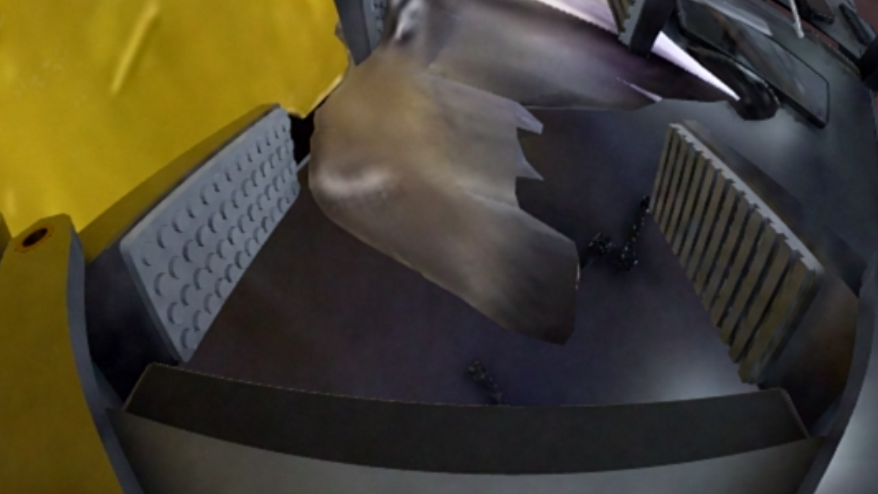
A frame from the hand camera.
| pixel (200, 10) left or right of hand | left |
| range to pixel (122, 90) from gripper tips (centimeters) | 18.2 |
| end effector to pixel (200, 10) axial (centimeters) | 10.0 |
